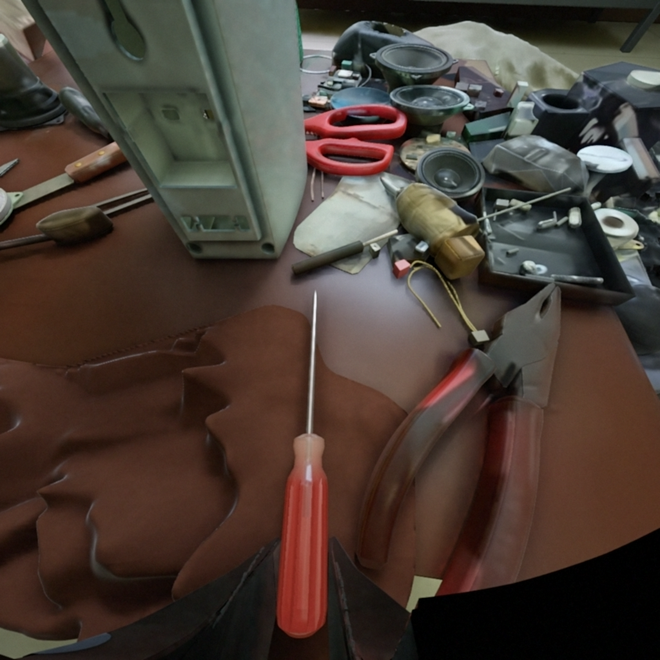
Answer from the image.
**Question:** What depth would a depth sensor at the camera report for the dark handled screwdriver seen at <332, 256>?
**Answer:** around 17.5 cm

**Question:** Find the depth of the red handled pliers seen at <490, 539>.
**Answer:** around 9.4 cm

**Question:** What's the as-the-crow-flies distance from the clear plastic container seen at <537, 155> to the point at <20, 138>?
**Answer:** around 52.9 cm

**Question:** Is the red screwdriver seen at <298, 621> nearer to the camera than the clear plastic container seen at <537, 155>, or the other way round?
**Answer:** the red screwdriver

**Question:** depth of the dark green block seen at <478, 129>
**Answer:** around 25.6 cm

